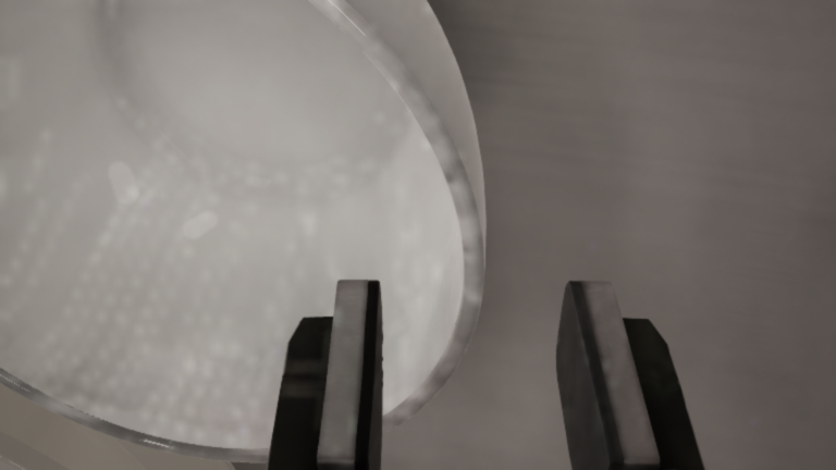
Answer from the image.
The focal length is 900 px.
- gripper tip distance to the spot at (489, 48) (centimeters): 8.4
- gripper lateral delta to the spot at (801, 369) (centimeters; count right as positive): 9.8
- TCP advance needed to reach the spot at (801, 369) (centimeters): 6.4
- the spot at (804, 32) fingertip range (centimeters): 10.2
